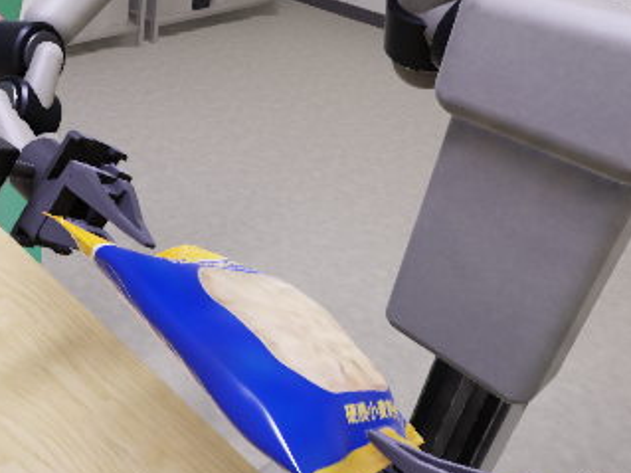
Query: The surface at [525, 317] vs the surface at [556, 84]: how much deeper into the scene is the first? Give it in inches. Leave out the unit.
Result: 5.2
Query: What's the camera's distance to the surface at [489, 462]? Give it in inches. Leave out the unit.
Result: 42.2
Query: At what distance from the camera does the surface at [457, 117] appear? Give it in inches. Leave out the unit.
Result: 28.3
